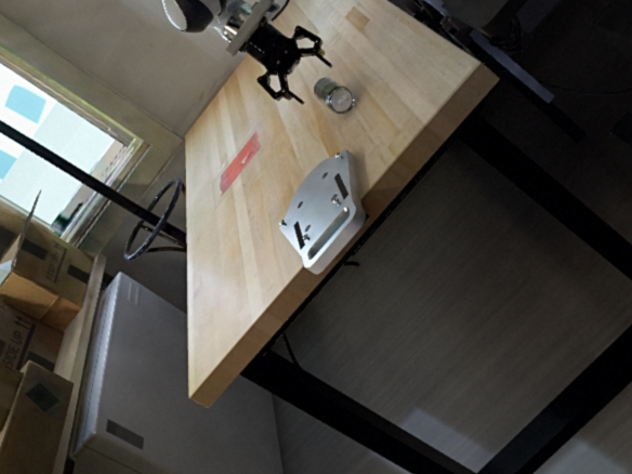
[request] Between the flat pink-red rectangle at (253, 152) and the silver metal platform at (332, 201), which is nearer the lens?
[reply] The silver metal platform.
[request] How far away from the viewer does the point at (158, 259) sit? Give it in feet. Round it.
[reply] 10 ft.
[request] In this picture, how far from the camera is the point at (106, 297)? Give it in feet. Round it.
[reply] 9 ft.
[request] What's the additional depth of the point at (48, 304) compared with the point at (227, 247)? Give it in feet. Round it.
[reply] 3 ft.
